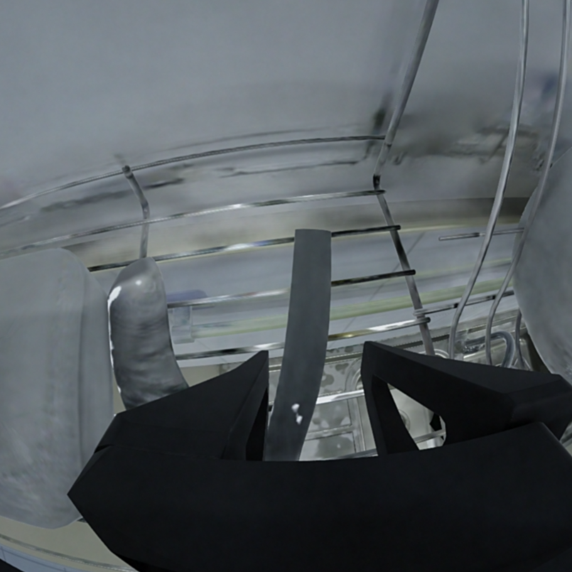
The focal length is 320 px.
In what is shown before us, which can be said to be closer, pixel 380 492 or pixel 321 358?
pixel 380 492

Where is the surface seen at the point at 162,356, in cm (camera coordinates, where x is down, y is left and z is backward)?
(3.0, 5.2, -12.8)

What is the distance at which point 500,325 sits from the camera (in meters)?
0.830

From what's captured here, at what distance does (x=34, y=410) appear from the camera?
0.087m

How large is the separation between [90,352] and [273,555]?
0.357ft

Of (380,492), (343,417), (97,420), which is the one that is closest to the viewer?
(380,492)

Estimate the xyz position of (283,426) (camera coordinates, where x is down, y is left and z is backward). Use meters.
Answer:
(0.056, 0.001, -0.120)

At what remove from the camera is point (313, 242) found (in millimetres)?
149

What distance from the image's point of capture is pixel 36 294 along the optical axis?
10.6cm

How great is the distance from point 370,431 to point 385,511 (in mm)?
987

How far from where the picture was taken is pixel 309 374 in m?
0.131

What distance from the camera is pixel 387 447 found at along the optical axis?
0.085 m

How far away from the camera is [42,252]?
0.115 m

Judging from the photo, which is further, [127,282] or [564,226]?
[127,282]

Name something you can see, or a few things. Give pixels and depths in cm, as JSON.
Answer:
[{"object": "dark grey utensil", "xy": [310, 348], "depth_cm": 13.5}, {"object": "wire dish rack", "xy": [524, 29], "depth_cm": 6.0}, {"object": "chrome tap spout", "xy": [512, 345], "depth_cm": 51.4}]

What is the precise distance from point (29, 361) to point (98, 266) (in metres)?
0.072

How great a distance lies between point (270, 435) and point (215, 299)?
66 mm

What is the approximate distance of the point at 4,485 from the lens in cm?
7.2
